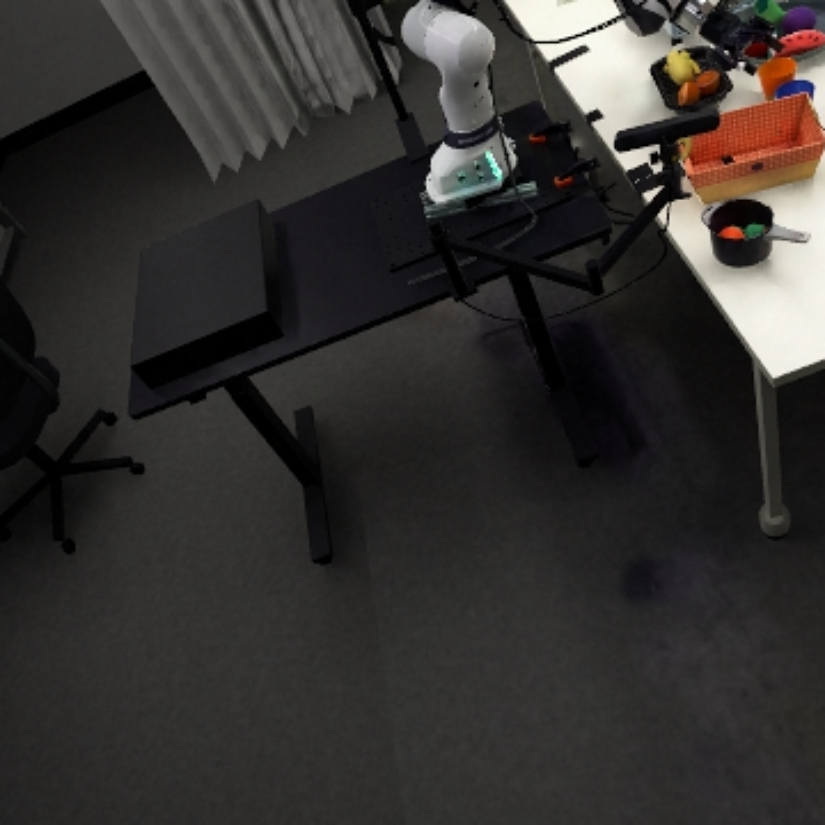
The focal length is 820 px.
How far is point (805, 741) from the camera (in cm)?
177.4
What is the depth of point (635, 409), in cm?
246.3
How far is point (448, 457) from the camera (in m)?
2.615
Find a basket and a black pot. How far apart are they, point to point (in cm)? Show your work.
Basket: at (782, 159), depth ≈ 164.8 cm
Black pot: at (734, 211), depth ≈ 163.6 cm
Gap in the image plane ≈ 14.8 cm
Depth gap = 164.8 − 163.6 = 1.2 cm
Total distance = √(gap in the image plane² + depth gap²) = √(14.8² + 1.2²) = 14.8 cm
